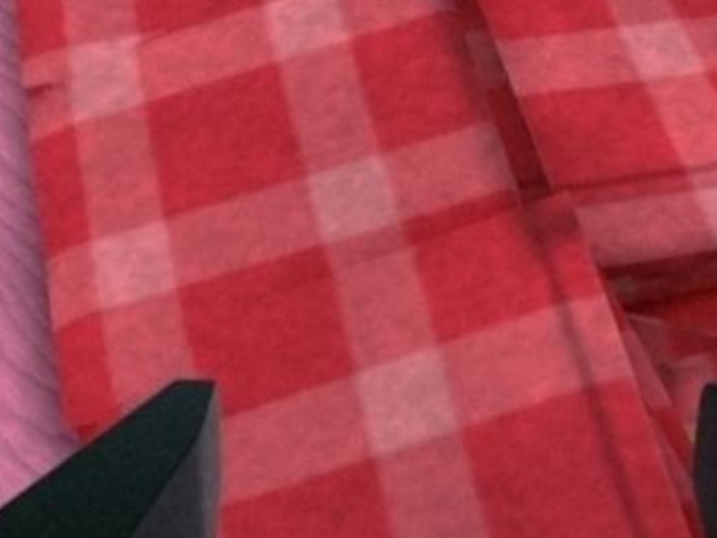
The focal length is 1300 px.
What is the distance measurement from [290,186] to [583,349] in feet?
0.202

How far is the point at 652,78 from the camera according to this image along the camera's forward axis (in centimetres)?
25.6

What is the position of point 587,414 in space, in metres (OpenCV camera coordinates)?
(0.033, 0.021, 0.188)

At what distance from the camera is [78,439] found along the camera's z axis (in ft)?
0.709

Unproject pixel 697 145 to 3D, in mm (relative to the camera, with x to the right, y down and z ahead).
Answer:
(64, -23, 248)

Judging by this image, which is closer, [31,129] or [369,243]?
[369,243]

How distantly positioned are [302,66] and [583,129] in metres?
0.055

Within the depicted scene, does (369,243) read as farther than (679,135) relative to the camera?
No

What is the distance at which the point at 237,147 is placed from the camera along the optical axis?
23.1cm

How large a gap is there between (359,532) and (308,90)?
0.273 ft

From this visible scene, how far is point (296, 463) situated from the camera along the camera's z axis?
0.653 ft

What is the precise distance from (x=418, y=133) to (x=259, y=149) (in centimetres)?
2.8

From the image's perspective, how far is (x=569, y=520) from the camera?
18.2 centimetres

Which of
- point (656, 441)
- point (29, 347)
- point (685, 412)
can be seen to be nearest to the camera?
point (656, 441)

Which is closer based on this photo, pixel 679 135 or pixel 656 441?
pixel 656 441

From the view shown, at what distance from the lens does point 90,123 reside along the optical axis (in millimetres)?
240

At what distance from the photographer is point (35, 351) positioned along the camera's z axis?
0.761 feet

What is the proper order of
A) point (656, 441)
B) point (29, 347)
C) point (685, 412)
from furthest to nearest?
point (29, 347) → point (685, 412) → point (656, 441)

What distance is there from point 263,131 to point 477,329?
5.9cm

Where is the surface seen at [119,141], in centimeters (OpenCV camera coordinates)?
(-4.4, -2.3, 23.7)

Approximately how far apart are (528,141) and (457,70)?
22 mm

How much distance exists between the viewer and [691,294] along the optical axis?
24.0 cm

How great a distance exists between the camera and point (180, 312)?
21.8cm
